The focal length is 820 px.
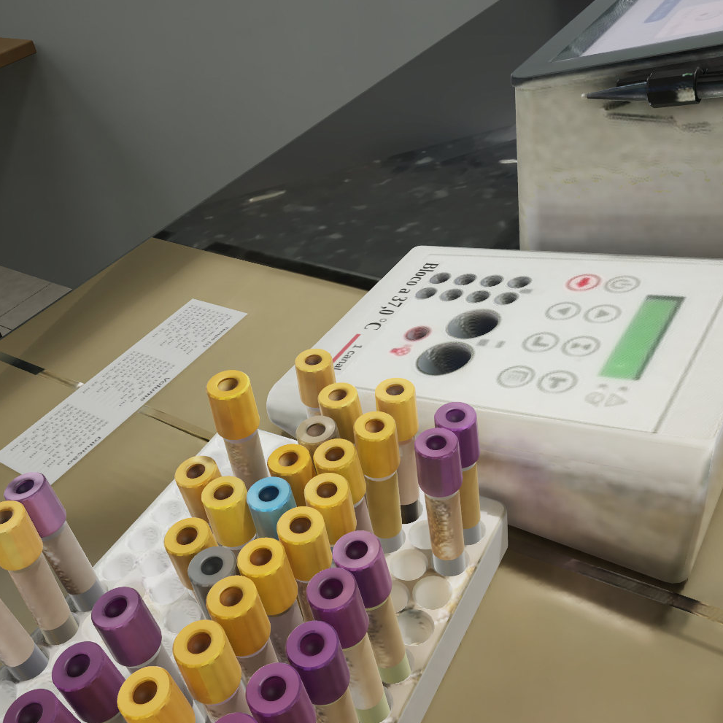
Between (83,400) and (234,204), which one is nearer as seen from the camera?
(83,400)

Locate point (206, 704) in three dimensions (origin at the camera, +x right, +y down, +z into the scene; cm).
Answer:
(-4.5, 10.0, 23.8)

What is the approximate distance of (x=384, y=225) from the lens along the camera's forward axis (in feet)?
1.91

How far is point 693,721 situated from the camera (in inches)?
11.00

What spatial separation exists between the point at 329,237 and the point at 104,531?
0.27 m

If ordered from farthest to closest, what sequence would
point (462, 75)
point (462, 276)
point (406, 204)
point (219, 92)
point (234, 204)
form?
point (219, 92), point (462, 75), point (234, 204), point (406, 204), point (462, 276)

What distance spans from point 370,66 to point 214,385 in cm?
118.6

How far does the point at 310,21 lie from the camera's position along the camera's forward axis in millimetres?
1367

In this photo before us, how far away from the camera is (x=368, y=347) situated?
15.56 inches

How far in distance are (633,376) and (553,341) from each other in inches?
1.75

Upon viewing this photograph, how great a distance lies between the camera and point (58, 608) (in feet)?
1.00

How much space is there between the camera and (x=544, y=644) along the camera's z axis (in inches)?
12.19

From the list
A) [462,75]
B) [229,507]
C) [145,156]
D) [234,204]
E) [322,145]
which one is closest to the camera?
[229,507]

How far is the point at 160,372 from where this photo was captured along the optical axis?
47.9 cm

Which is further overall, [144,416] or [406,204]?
[406,204]

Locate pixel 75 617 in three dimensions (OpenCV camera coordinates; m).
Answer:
(-0.113, 0.101, 0.323)

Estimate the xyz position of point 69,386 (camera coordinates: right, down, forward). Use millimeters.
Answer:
(-172, 15, 481)

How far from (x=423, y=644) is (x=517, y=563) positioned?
0.07 m

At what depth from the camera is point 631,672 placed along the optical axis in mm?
296

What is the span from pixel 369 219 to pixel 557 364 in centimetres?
28.0

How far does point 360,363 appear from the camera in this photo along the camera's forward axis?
38.5cm

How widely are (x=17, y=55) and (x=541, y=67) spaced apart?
1.71 m

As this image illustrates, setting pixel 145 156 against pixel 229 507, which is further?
pixel 145 156
